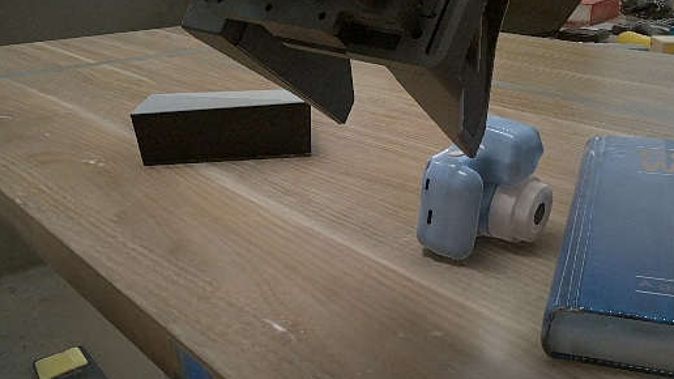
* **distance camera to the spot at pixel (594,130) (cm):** 58
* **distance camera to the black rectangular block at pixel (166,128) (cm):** 52
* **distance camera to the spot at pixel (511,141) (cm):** 36
